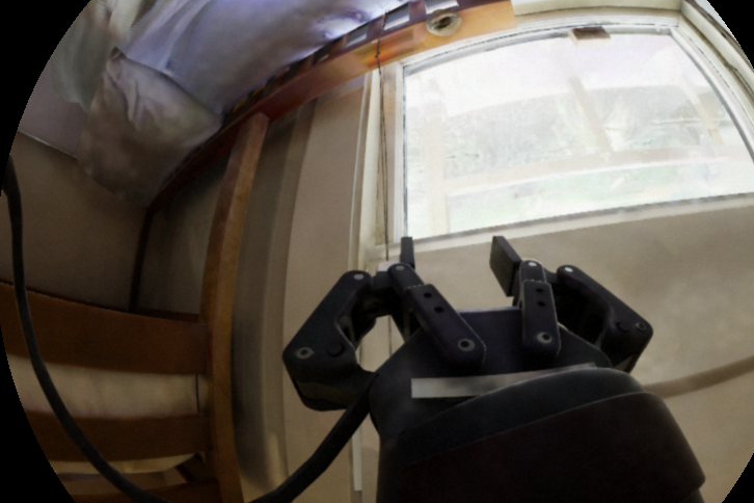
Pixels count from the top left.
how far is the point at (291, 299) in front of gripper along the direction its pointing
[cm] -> 23 cm
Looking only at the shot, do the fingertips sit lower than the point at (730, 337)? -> no
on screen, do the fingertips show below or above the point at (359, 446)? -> above
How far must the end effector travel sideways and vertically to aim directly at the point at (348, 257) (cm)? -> left by 11 cm, down by 12 cm
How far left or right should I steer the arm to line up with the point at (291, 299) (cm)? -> left by 23 cm
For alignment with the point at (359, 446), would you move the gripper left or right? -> left
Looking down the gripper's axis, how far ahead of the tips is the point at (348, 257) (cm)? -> 23 cm
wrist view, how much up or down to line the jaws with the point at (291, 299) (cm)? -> down by 21 cm
